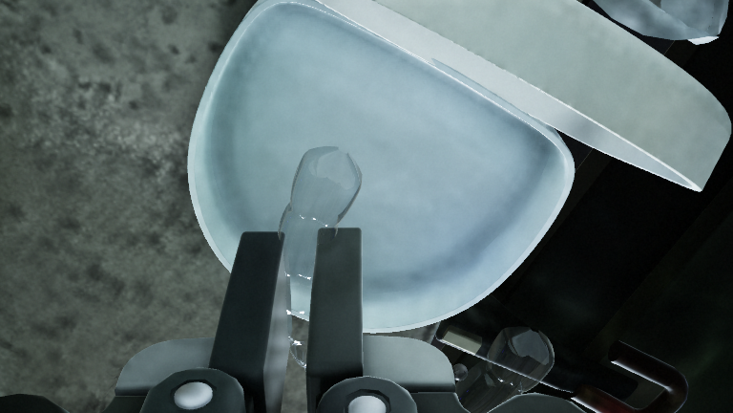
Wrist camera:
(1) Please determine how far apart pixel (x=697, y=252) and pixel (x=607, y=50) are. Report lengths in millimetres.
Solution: About 238 millimeters
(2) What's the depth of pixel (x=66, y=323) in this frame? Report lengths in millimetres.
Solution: About 224 millimeters
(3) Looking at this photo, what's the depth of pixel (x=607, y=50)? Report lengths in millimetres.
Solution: About 110 millimeters
